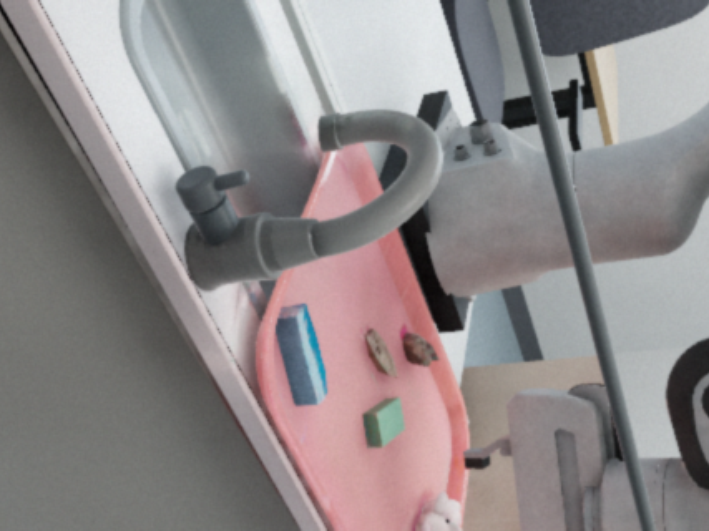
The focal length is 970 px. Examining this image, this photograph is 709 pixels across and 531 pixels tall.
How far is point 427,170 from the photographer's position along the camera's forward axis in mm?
562

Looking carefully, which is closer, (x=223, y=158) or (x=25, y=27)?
(x=25, y=27)

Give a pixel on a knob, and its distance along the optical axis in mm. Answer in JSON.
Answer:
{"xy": [193, 183], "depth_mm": 543}

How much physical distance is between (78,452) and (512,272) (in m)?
0.45

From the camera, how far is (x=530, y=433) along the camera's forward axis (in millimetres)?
778

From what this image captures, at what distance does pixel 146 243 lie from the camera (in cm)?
55.3

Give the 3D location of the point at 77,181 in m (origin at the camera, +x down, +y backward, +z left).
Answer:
(-0.046, -0.524, 0.151)

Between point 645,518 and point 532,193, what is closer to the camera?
point 645,518

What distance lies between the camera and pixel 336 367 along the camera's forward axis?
0.74 metres

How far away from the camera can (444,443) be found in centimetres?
98.3

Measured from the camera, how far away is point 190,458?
67.4 cm

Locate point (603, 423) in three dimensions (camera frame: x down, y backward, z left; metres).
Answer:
(0.124, -0.763, -0.195)

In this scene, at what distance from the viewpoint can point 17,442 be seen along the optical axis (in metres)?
0.70

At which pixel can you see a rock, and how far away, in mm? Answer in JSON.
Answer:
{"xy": [414, 344], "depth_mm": 894}

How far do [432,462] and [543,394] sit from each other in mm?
200

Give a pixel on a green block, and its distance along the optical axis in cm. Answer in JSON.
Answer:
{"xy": [381, 428], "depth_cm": 78.1}

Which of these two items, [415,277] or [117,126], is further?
[415,277]

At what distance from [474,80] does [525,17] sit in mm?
2199

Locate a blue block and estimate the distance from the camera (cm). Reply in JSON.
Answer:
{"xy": [294, 337], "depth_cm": 64.7}

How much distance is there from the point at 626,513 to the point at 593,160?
331 millimetres

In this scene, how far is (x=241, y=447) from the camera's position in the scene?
0.65 m
